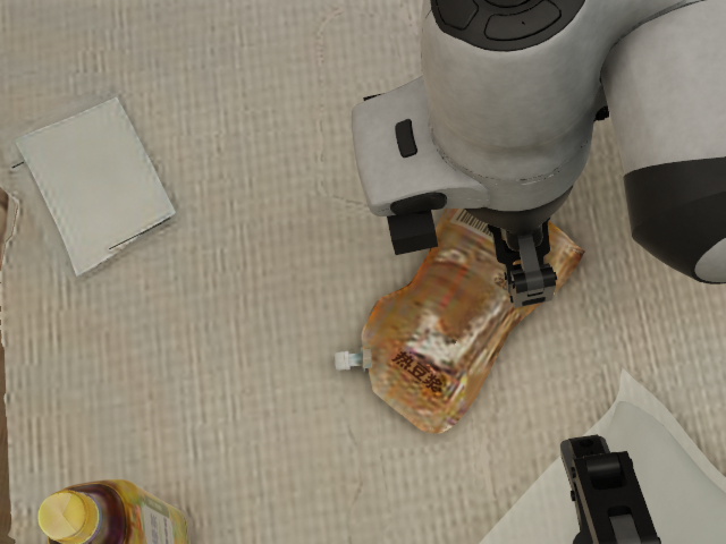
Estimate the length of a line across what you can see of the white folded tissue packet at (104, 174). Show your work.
Actual size ≈ 10.7 cm
Opposite edges: (28, 207), (147, 156)
Size in pixels = √((147 − 28)² + (207 − 156)²) = 129 px
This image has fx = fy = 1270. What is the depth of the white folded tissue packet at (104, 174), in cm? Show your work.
Depth = focal length × actual size / size in pixels = 1270 × 10.7 / 129 = 105.3 cm
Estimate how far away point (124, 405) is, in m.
0.980
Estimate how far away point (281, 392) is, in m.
0.969
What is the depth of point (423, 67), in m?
0.606
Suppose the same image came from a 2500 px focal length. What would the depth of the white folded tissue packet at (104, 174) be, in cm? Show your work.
Depth = focal length × actual size / size in pixels = 2500 × 10.7 / 129 = 207.4 cm
